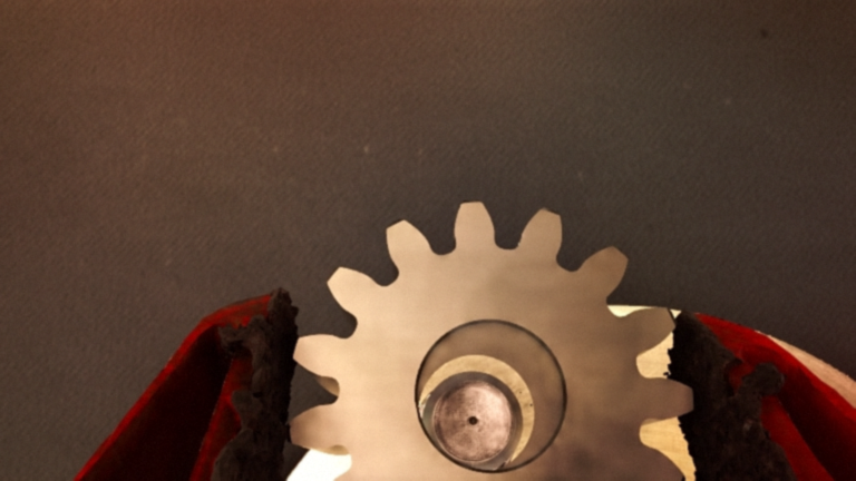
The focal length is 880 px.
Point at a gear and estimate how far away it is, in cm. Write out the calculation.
Position in the image: (591, 421)
Edges: (294, 340), (664, 340)
Span in pixels = 664 - 294 = 370 px
Real span ≈ 3.9 cm
Depth = focal length × real span / span in pixels = 880 × 3.9 / 370 = 9.3 cm
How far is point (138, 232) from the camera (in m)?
0.17
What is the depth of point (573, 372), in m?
0.09
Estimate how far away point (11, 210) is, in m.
0.17
